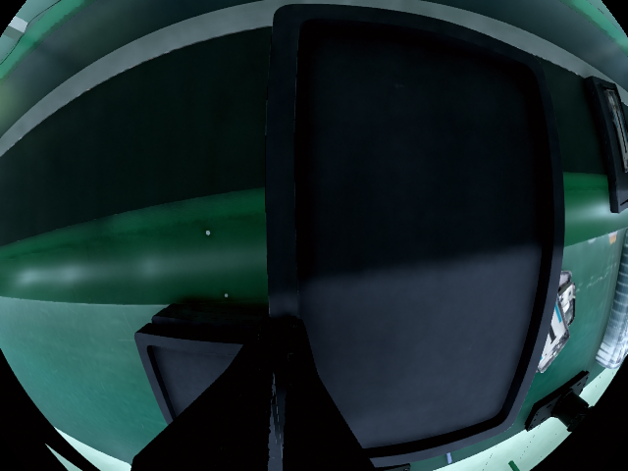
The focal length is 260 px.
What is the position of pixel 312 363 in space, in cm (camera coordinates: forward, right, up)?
(7.2, 0.0, -3.9)

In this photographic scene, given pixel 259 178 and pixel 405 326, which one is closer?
pixel 405 326

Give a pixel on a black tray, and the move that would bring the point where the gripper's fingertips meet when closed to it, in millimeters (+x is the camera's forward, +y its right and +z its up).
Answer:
(197, 323), offset (96, -89, -39)

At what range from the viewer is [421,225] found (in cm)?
10.5

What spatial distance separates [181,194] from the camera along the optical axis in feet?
0.756

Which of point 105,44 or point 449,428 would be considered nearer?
point 449,428

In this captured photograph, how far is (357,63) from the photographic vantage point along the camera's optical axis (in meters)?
0.099

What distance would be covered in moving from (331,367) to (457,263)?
7.7cm

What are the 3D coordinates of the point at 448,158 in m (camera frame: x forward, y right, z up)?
(0.102, 0.062, 0.035)

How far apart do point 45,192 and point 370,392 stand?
0.463 meters

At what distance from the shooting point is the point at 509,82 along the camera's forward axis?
98 mm

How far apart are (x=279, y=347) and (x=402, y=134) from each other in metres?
0.105

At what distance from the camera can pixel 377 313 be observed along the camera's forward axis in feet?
0.354

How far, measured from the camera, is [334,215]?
0.105 metres

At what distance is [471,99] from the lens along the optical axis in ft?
0.328

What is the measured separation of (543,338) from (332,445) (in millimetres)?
144

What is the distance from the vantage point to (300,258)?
10.6 centimetres
